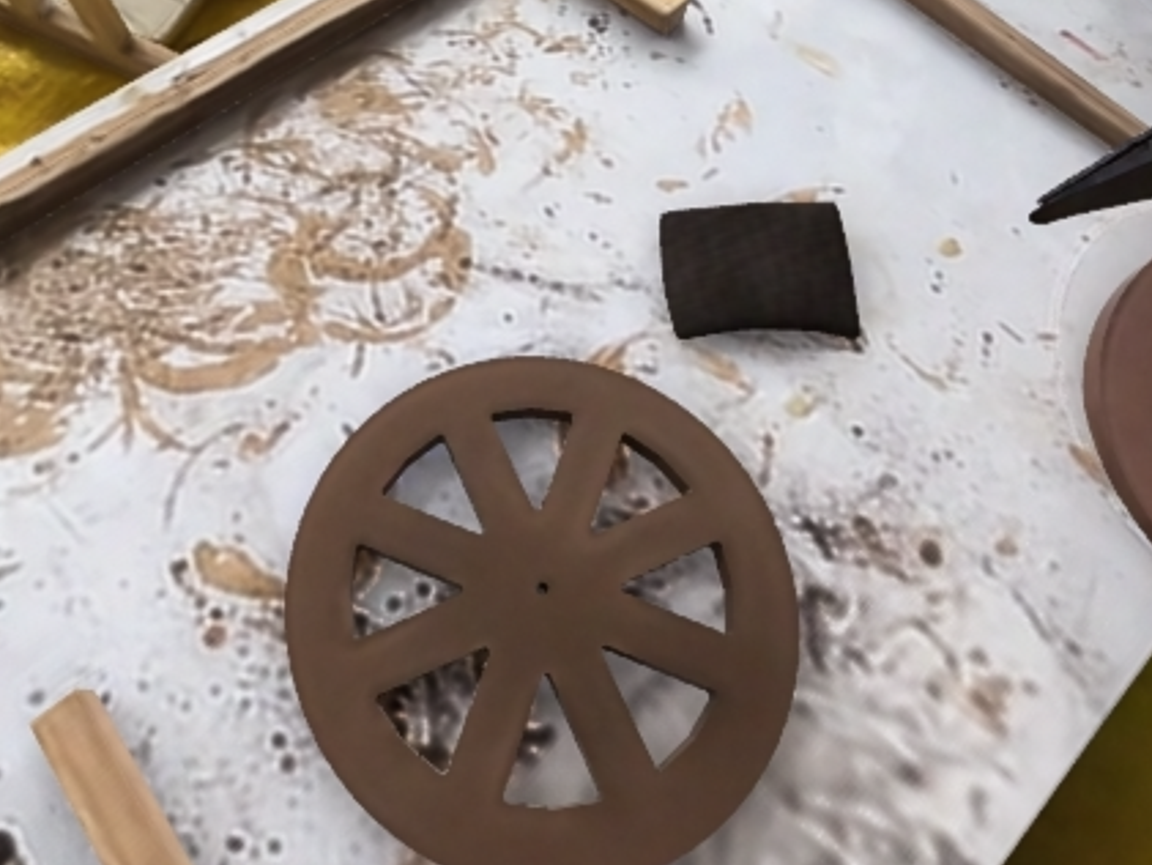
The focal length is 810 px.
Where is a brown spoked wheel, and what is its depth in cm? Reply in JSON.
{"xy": [373, 767], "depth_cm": 18.8}
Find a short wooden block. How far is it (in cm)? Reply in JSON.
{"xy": [146, 855], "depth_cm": 17.7}
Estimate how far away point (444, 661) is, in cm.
19.8
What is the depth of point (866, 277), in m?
0.256
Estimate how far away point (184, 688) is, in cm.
20.3
